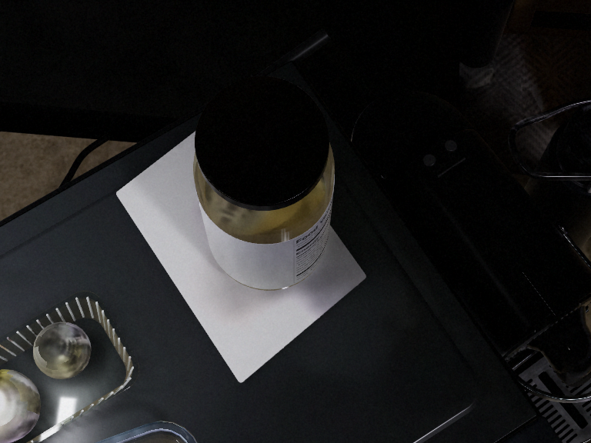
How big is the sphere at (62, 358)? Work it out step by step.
Real span ~ 3.7 cm
Endpoints: (62, 322), (62, 379)
Span in the image = 379 - 322 = 57 px
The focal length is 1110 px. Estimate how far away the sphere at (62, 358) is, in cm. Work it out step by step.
Depth = focal length * real span / span in the image = 1110 * 3.7 / 57 = 72.1 cm
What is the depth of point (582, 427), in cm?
97.9
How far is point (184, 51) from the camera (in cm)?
118.7
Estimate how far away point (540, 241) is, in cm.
85.3
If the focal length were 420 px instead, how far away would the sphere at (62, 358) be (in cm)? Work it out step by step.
Depth = focal length * real span / span in the image = 420 * 3.7 / 57 = 27.3 cm
